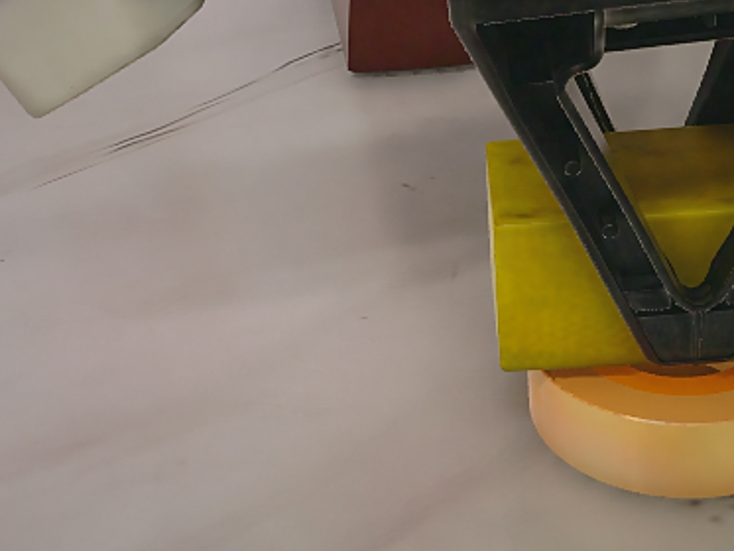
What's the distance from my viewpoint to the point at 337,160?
32.3 centimetres
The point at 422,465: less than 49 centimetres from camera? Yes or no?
Yes
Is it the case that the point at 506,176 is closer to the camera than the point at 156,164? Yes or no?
Yes
